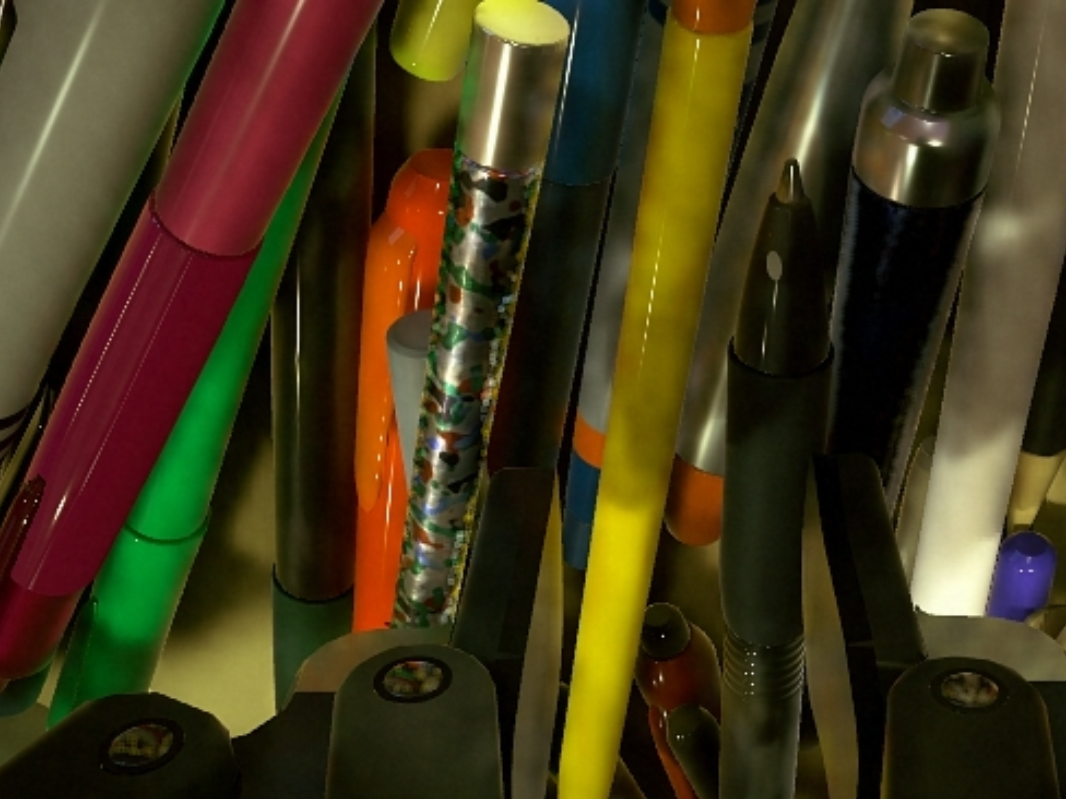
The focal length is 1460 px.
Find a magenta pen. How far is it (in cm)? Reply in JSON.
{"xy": [265, 68], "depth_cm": 11.3}
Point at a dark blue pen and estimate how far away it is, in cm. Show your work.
Position in the image: (903, 276)
Endpoints: (841, 246), (963, 270)
Size in the image = sqrt((963 - 841)**2 + (270 - 246)**2) = 124 px
Real size ~ 1.2 cm
Distance from the camera = focal length * real size / size in the image = 1460 * 1.2 / 124 = 14.1 cm
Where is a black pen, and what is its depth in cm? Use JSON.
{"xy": [796, 404], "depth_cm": 14.8}
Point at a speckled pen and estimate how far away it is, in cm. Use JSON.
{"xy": [488, 256], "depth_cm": 12.5}
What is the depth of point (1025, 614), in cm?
18.0
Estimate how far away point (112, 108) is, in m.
0.12
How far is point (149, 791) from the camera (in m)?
0.10
